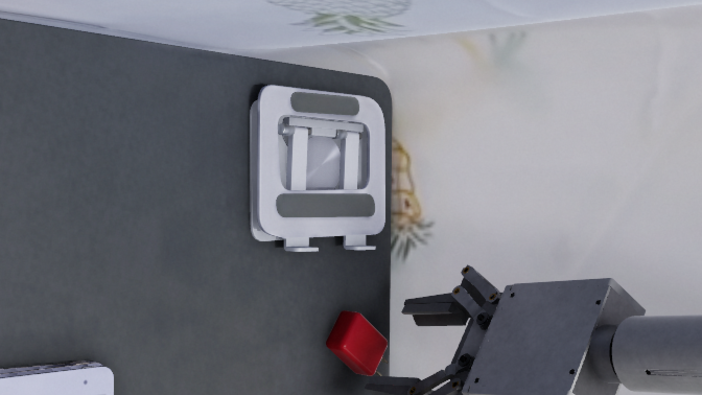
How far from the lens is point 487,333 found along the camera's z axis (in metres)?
0.728

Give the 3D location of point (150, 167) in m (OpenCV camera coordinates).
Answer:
(-0.140, -0.021, 0.711)

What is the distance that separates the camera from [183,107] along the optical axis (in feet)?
2.401

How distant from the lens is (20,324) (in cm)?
63.8

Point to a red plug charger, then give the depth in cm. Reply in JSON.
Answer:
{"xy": [352, 333], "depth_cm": 82.9}

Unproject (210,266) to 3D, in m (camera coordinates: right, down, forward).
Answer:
(-0.104, 0.051, 0.751)

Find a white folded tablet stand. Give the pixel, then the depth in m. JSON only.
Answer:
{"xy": [290, 193], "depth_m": 0.787}

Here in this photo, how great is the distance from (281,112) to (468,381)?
244 mm

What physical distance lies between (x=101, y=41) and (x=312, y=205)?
0.216 metres

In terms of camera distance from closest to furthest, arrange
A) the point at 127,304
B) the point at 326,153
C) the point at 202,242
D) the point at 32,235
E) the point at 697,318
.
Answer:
the point at 697,318 < the point at 32,235 < the point at 127,304 < the point at 202,242 < the point at 326,153

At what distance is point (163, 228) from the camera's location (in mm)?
720

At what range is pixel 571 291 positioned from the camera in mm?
694

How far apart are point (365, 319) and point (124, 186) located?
0.808 feet

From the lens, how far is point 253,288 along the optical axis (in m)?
0.782

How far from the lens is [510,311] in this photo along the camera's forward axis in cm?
72.5

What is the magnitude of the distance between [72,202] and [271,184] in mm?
164

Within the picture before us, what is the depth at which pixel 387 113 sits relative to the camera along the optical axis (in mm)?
895

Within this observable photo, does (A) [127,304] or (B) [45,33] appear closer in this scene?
(B) [45,33]

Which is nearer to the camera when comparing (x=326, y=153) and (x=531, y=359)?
(x=531, y=359)
